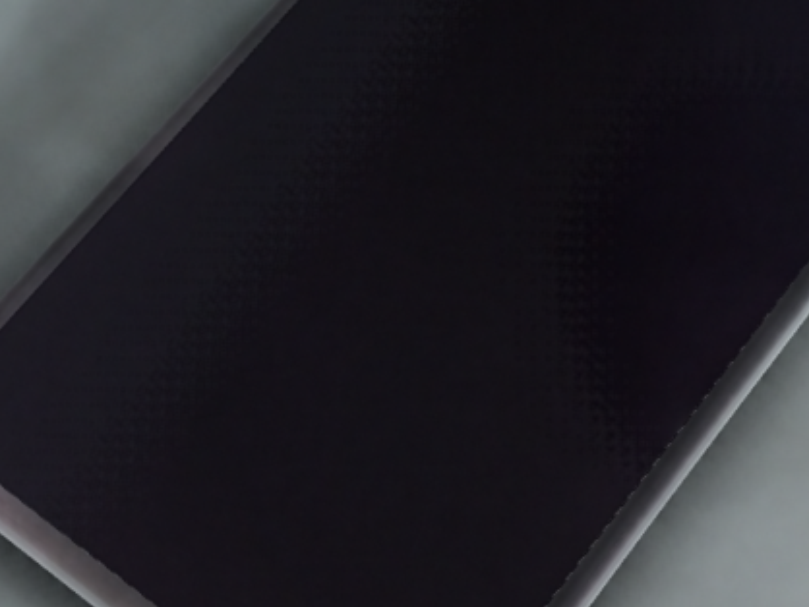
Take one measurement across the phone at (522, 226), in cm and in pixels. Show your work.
Actual size ≈ 7.2 cm
Opposite edges: (254, 25), (747, 395)
Size in pixels = √((747 - 254)² + (395 - 25)²) = 616 px
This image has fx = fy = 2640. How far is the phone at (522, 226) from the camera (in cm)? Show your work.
Distance = focal length · actual size / size in pixels = 2640 · 7.2 / 616 = 30.9 cm
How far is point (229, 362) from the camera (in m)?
0.292
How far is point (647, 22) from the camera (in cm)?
31.5
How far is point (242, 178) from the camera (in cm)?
30.0
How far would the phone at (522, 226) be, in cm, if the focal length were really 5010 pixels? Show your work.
Distance = focal length · actual size / size in pixels = 5010 · 7.2 / 616 = 58.6 cm
